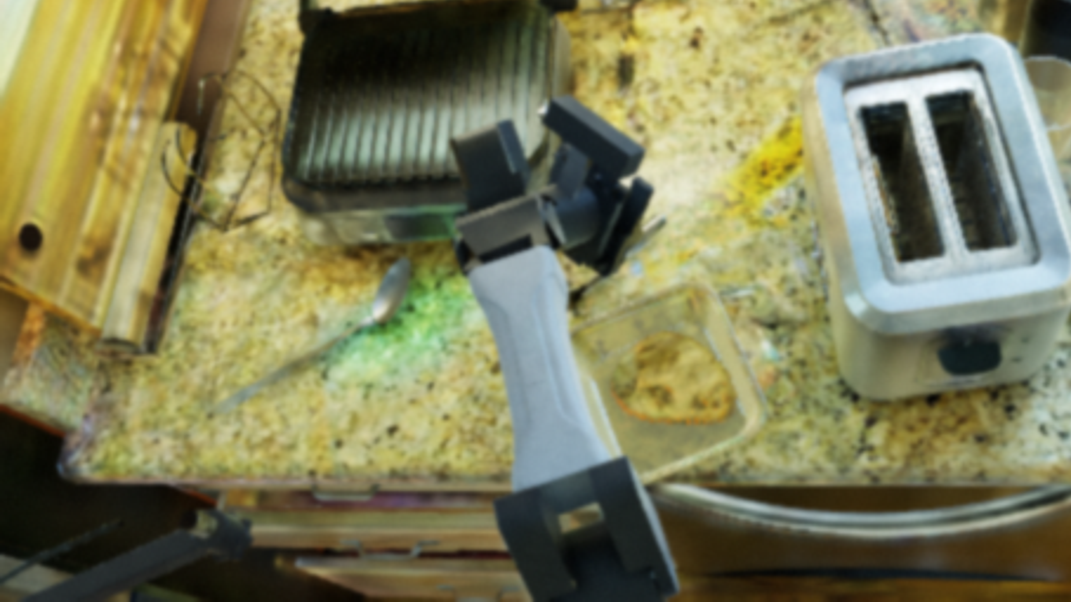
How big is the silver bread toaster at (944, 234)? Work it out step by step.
Real size ≈ 30.2 cm
Opposite edges: (911, 42), (972, 389)
Size in the image = √((972 - 911)² + (389 - 42)²) = 352 px
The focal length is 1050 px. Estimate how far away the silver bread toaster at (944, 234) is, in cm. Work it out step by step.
Depth = focal length · real size / size in the image = 1050 · 30.2 / 352 = 90.1 cm
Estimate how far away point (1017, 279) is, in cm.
78.9
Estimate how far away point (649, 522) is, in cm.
66.1
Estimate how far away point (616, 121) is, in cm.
115.7
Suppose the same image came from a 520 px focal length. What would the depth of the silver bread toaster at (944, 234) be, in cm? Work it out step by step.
Depth = focal length · real size / size in the image = 520 · 30.2 / 352 = 44.6 cm
